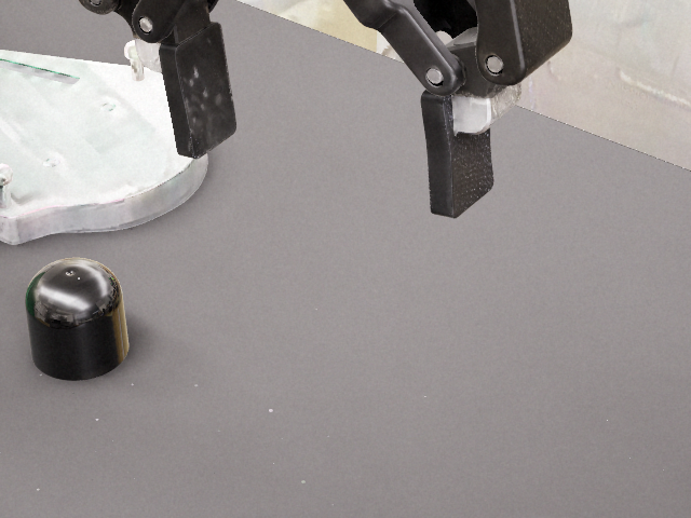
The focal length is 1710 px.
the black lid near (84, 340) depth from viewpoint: 90.3 cm
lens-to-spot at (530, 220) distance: 103.5 cm
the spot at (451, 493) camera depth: 84.9 cm
